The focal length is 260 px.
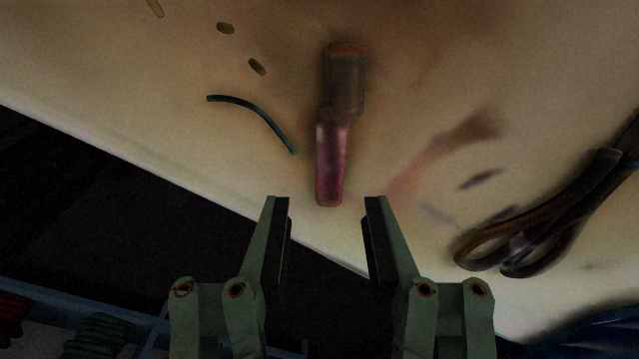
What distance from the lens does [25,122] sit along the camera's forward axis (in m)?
0.55

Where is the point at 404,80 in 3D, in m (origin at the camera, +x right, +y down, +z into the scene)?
(0.043, -0.050, 0.131)

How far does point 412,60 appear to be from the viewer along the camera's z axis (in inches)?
4.93

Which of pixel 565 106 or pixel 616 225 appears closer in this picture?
pixel 565 106

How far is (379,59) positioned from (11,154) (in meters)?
0.73

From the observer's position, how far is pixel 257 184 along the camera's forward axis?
0.17m

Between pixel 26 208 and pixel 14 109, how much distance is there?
0.54 m

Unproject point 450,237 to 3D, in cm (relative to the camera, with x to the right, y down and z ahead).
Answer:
(10.5, 4.7, 20.9)

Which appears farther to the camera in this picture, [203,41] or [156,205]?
[156,205]

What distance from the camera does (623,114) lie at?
14.2 cm

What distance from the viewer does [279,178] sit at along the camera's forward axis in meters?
0.17

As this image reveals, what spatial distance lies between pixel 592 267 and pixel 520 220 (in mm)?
126

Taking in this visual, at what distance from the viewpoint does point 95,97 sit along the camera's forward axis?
13.7 cm

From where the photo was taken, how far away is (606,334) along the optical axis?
275mm

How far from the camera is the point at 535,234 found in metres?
0.19

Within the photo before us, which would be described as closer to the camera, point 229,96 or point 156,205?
point 229,96

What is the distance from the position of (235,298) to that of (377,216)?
0.07 m

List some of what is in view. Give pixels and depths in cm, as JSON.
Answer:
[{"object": "scissors", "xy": [602, 170], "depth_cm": 15.3}]
